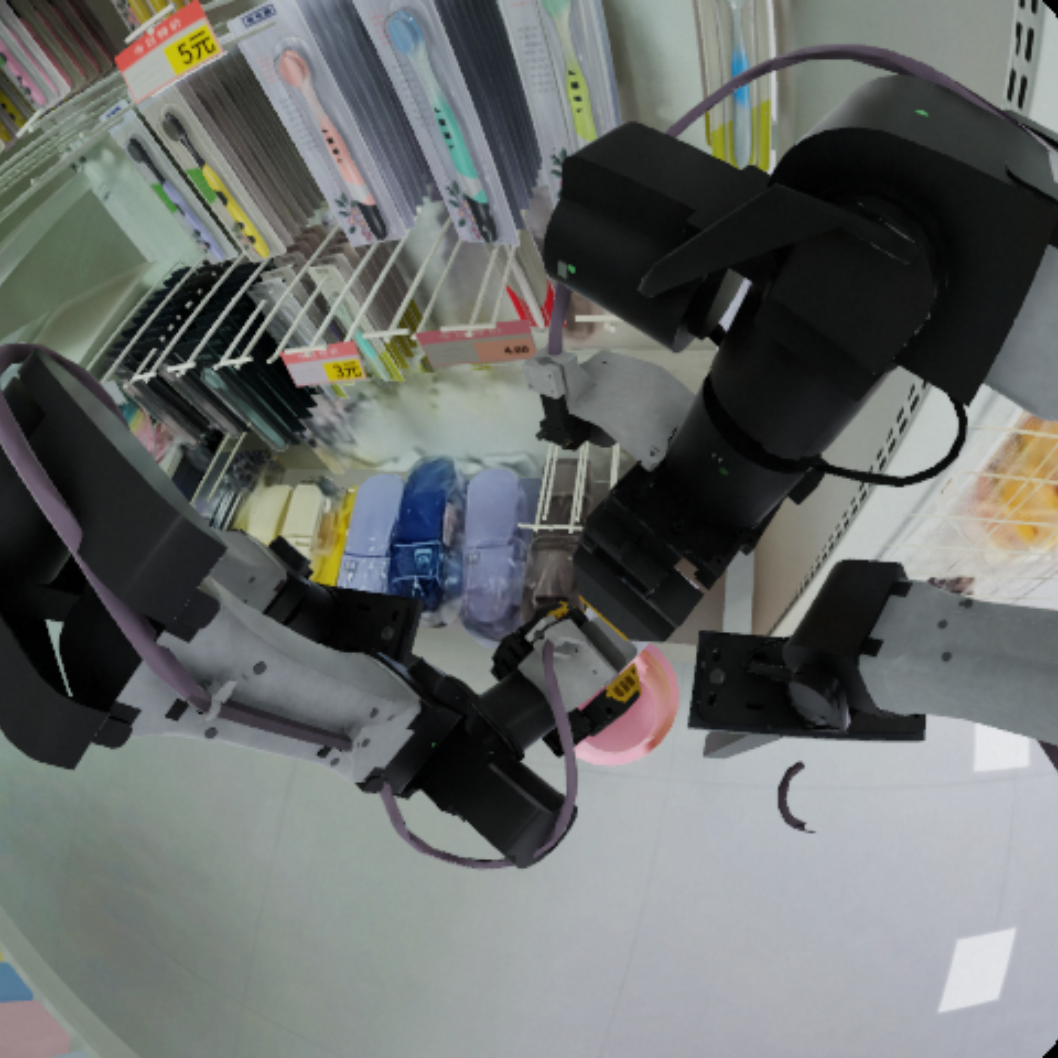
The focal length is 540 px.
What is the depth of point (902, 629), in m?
0.207
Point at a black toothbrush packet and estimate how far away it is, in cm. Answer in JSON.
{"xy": [250, 402], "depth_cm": 60.2}
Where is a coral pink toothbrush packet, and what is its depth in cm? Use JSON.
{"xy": [311, 98], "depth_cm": 27.4}
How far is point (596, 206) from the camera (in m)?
0.153
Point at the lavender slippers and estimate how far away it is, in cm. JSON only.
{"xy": [501, 580], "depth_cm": 90.3}
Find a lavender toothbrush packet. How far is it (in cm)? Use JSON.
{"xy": [203, 225], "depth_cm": 45.3}
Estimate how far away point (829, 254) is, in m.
0.081
